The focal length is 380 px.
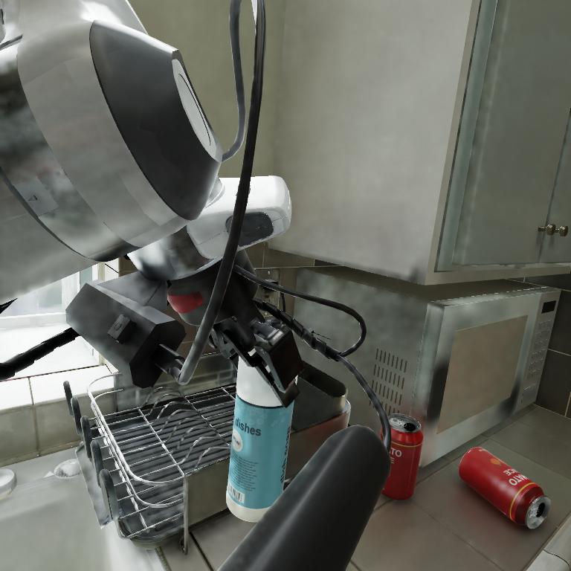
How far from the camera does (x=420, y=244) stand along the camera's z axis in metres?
0.542

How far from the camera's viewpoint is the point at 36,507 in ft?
1.861

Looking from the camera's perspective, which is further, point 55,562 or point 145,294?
point 55,562

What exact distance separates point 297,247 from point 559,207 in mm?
498

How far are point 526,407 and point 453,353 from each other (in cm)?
49.8

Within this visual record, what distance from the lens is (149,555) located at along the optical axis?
47.3 cm

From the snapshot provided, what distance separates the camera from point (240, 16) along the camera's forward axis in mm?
705

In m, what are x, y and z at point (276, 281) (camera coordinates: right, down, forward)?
(-0.021, -0.009, 0.841)

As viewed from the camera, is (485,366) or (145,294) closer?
(145,294)

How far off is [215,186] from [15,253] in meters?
0.141

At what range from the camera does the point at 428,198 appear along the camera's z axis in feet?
1.732

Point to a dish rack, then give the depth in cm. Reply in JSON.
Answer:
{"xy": [209, 499], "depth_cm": 47.7}

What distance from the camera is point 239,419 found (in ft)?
1.254

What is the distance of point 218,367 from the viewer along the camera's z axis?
0.820 m

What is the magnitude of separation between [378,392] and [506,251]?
33.3cm

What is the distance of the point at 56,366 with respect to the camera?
0.757 m

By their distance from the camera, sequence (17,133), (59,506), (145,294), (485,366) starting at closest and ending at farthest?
(17,133) < (145,294) < (59,506) < (485,366)

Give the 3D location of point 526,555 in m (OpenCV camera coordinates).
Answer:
(0.333, 0.373, 0.523)
